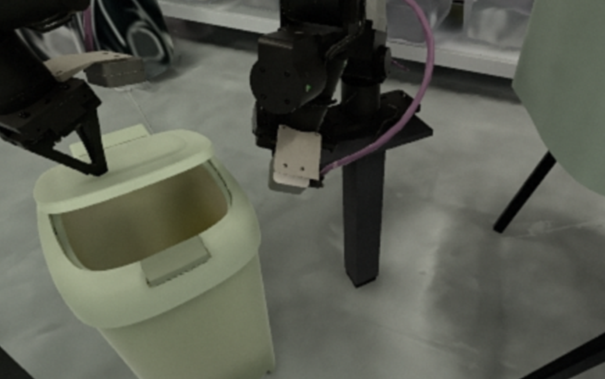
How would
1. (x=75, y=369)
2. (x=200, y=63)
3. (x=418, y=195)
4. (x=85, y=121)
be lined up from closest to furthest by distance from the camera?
(x=85, y=121), (x=75, y=369), (x=418, y=195), (x=200, y=63)

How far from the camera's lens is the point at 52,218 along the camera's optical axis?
0.55 m

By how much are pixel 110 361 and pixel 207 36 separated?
1621 millimetres

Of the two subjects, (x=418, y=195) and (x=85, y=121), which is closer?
(x=85, y=121)

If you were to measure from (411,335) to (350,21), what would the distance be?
2.048 feet

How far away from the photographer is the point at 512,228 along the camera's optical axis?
987 millimetres

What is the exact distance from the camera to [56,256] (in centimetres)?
50.2

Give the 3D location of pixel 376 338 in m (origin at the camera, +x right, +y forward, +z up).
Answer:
(0.153, 0.813, -0.293)

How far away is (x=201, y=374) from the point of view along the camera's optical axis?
63.0 centimetres

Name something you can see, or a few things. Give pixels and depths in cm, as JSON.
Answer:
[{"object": "pale green trash bin", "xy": [129, 226], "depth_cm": 75.2}]

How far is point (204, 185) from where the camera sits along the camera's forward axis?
732 millimetres

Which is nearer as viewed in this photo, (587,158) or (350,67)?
(587,158)

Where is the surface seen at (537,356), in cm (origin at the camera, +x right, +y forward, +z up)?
(45.5, 74.0, -32.1)

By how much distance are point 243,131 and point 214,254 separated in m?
0.96

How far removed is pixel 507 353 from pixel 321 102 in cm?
62.5

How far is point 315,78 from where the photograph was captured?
0.42m

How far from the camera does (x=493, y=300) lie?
33.11 inches

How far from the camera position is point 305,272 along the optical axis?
0.95 meters
